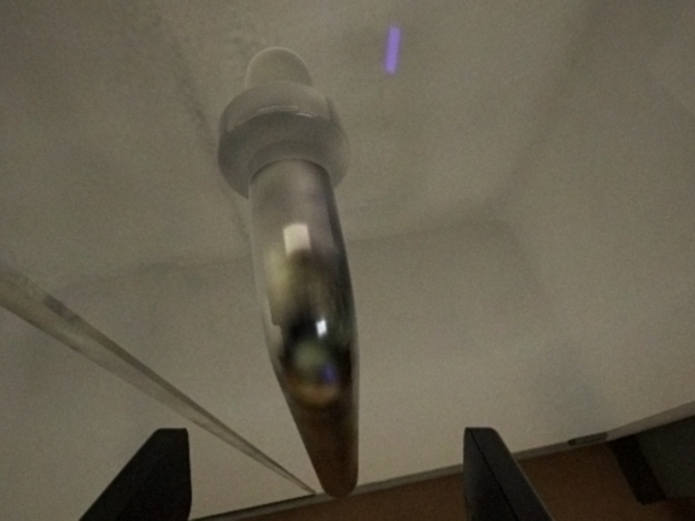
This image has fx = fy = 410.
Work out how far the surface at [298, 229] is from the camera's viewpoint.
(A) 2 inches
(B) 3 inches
B

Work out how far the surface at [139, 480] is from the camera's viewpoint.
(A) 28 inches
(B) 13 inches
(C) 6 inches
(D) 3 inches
D

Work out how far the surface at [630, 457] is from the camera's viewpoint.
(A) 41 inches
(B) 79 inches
A

